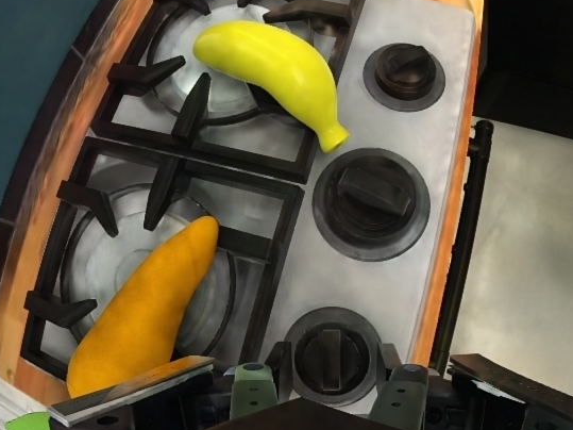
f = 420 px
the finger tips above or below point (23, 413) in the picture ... above
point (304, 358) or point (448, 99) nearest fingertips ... point (304, 358)
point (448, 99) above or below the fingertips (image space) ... above
